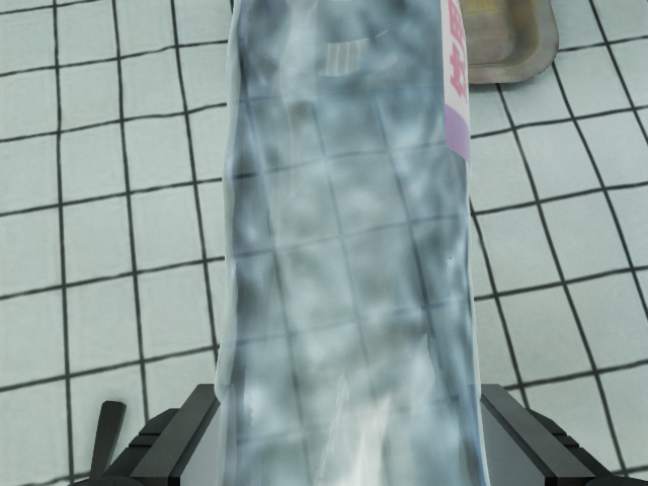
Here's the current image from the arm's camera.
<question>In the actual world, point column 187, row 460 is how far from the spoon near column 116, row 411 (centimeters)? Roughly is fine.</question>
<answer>About 19 cm.</answer>
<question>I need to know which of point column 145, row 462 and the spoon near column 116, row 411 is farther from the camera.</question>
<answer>The spoon near column 116, row 411.</answer>
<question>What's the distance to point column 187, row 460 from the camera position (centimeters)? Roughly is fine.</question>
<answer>About 6 cm.</answer>
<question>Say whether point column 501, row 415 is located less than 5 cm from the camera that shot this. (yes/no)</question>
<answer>No.</answer>
